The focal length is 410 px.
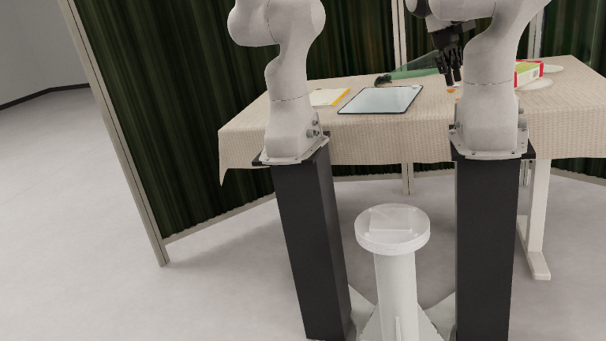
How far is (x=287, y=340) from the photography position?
4.773 feet

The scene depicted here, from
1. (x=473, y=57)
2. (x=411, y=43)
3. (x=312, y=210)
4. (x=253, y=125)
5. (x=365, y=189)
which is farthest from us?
(x=365, y=189)

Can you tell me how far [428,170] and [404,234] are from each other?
1.18 meters

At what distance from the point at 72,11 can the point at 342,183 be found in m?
1.60

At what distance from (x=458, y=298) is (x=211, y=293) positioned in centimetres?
102.8

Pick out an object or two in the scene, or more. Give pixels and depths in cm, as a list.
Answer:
- cream book [316, 97]: 157.6 cm
- whiteboard [400, 104]: 133.7 cm
- white round plate [537, 82]: 129.6 cm
- green spray bottle [424, 65]: 158.1 cm

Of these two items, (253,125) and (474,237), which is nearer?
(474,237)

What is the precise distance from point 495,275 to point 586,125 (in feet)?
1.55

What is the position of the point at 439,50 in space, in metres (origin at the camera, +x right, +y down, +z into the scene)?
(0.413, -0.363, 1.231)

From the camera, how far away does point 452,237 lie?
1.83m

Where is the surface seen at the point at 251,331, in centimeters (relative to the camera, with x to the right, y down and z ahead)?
(-19.2, 60.1, 151.9)

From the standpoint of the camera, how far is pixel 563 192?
200.5 centimetres

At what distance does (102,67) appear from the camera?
1.63 metres

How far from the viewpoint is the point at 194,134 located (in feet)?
6.25

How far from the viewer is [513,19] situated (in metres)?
0.85

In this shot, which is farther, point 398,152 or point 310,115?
point 398,152

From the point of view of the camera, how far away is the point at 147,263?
2.04 meters

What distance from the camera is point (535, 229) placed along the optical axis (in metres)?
1.57
